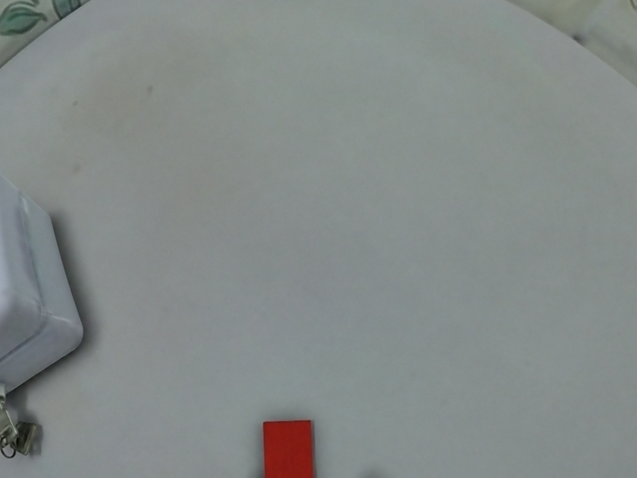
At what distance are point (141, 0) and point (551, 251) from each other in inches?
15.72

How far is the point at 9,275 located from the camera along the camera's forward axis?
10.5 centimetres

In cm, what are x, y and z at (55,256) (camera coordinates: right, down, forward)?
(-13.4, 0.7, 15.8)

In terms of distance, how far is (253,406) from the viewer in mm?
141

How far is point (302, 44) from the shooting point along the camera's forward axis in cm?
24.2

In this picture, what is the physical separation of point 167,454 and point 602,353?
21.7 cm

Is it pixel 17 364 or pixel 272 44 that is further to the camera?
pixel 272 44

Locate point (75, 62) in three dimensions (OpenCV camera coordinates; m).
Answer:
(-0.202, -0.157, 0.248)

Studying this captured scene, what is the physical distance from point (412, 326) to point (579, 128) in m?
0.199

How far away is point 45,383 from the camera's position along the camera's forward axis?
0.456 ft

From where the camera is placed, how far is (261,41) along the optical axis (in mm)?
245

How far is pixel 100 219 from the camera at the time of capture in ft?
0.588

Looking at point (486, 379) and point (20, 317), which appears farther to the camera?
point (486, 379)

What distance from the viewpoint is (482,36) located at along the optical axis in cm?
25.8

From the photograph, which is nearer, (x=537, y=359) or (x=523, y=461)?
(x=523, y=461)

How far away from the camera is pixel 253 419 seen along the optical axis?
0.139 metres

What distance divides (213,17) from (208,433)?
0.974 ft

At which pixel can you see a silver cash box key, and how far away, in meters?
[0, 419], 0.113 meters

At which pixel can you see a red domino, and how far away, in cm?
(295, 442), 12.8 cm
